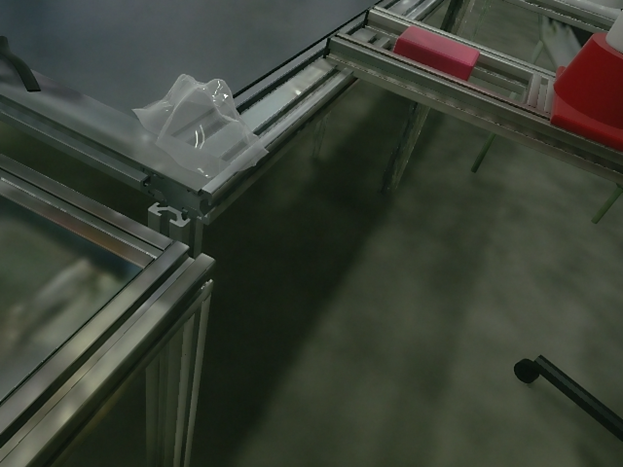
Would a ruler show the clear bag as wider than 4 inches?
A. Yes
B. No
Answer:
B
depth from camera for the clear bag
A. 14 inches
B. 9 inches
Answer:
A
